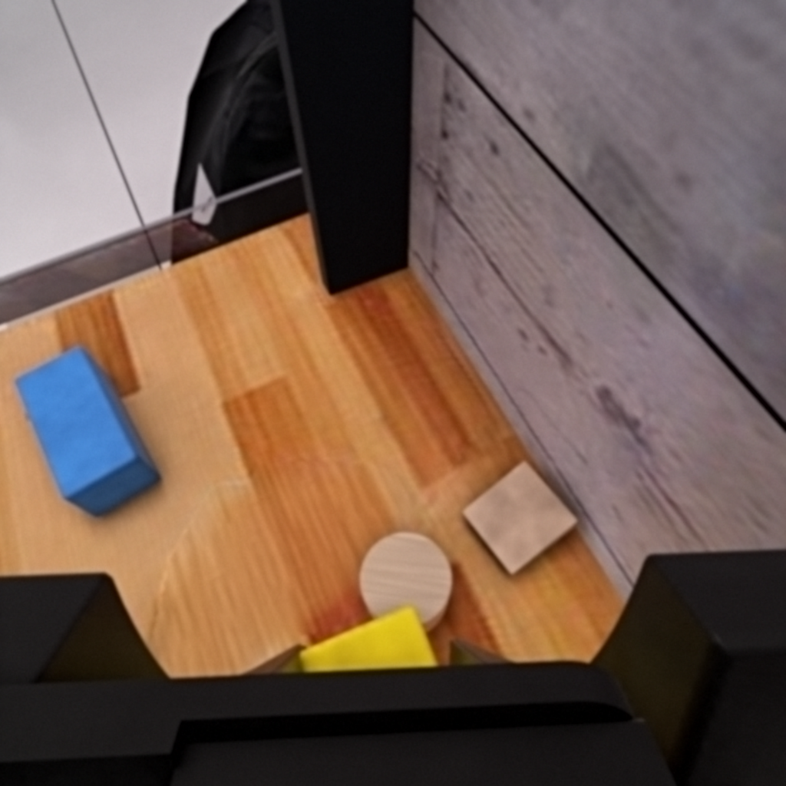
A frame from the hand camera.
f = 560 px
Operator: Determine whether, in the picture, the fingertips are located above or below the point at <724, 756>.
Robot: above
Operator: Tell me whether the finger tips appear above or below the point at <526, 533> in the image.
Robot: below
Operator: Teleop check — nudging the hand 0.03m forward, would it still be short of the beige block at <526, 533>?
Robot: yes
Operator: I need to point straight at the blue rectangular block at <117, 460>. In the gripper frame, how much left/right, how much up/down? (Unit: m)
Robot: left: 0.096m, up: 0.013m
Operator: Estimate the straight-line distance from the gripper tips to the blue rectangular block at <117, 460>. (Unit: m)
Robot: 0.127m
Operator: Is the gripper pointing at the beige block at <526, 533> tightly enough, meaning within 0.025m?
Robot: no
